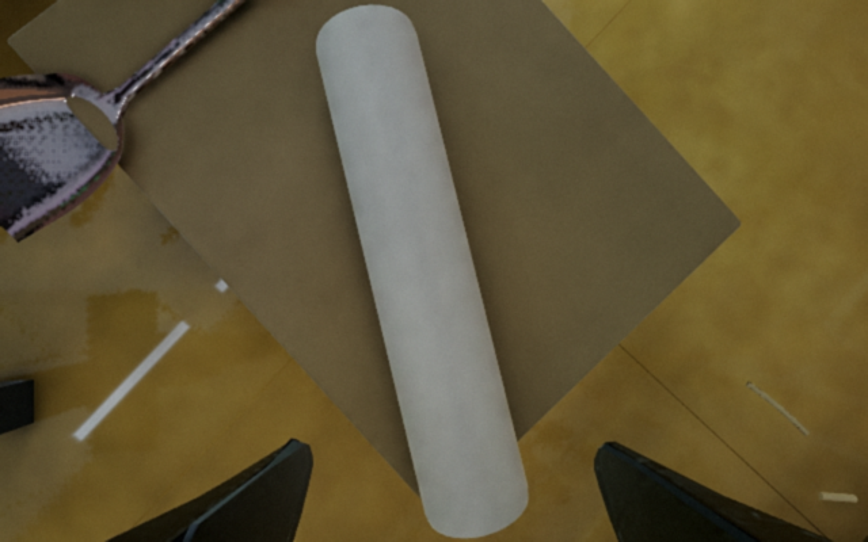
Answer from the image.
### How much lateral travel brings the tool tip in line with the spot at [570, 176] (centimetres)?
right by 9.0

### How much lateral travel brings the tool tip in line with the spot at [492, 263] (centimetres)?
right by 3.5

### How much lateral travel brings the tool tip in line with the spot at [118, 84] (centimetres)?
left by 21.4

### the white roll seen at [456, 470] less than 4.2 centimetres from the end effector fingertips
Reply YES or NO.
NO.

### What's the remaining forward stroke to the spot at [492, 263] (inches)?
6.1

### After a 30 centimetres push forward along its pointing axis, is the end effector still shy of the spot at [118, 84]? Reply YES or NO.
NO.

